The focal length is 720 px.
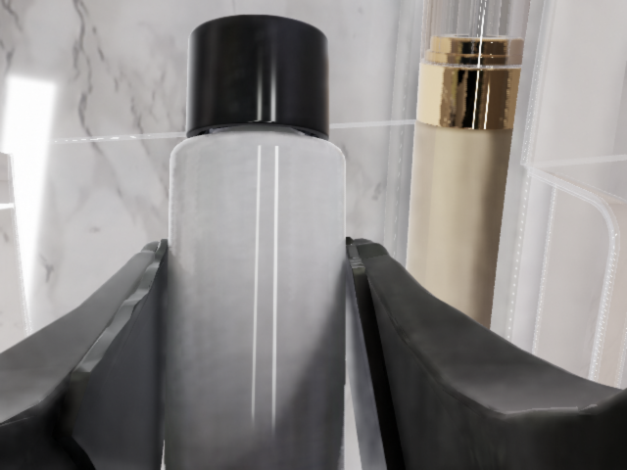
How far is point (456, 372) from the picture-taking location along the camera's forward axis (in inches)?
3.25

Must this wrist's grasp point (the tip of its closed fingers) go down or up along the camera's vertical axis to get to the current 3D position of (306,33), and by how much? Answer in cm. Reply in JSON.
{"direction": "up", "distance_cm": 3.8}

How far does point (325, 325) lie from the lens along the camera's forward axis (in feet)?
0.42

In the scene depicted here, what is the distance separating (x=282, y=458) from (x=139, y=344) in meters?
0.03

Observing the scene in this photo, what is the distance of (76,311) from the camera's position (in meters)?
0.11

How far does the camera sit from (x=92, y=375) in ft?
0.28

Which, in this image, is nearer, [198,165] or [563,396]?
[563,396]

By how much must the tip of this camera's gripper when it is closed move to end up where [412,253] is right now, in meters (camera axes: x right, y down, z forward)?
(0.044, 0.005, 0.091)

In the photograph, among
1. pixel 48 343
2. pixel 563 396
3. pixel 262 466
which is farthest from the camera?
pixel 262 466

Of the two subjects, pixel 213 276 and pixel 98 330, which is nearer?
pixel 98 330

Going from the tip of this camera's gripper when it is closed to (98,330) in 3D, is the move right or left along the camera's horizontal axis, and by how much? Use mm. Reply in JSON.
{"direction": "left", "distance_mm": 18}

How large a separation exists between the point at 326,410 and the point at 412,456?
31 millimetres

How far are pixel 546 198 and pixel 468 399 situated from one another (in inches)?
4.98

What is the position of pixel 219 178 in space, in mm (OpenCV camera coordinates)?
(-16, -10, 125)

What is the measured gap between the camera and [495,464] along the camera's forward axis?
0.06m

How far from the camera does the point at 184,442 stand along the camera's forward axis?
12.5 cm

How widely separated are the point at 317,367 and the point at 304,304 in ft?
0.04

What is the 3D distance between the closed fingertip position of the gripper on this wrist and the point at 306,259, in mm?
20

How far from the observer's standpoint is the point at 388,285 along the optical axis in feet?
0.38

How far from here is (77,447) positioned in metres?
0.08

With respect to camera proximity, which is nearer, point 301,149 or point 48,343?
point 48,343

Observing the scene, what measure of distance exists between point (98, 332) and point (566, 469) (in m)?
0.07

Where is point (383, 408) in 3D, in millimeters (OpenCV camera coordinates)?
(11, 26, 110)

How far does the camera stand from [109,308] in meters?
0.11

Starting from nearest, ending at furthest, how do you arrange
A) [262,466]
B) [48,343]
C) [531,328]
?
[48,343] → [262,466] → [531,328]

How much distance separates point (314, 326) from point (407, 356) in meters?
0.03

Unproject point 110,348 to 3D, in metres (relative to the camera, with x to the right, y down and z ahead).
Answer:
(-0.026, 0.015, 0.093)
